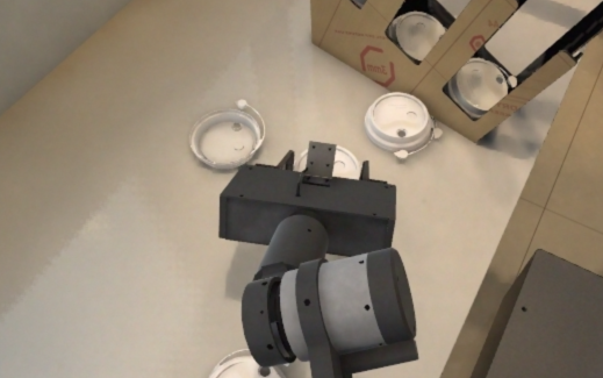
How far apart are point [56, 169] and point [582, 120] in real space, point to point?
158.7 centimeters
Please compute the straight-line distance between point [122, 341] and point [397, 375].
29.6 centimeters
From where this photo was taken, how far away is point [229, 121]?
77.9 centimeters
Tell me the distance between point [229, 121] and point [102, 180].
17.6 centimeters
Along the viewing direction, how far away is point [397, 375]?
58.6 centimeters
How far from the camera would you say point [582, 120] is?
175.3 centimeters
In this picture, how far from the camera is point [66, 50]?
85.1 centimeters
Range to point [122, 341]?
62.2 centimeters
